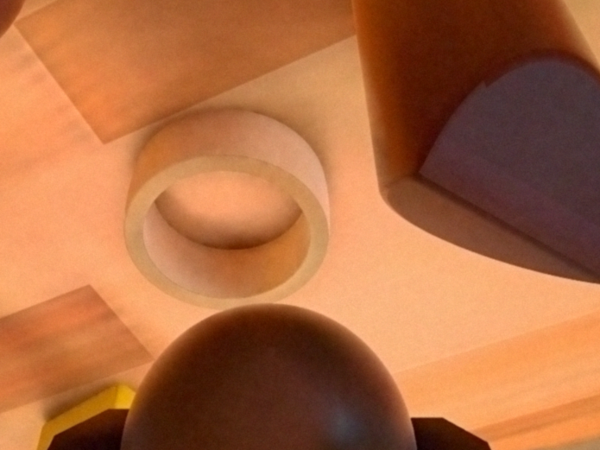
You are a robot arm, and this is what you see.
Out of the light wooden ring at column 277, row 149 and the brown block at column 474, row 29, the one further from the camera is the light wooden ring.
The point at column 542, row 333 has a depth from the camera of 20.9cm.
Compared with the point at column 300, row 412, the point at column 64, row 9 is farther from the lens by 5.8cm.
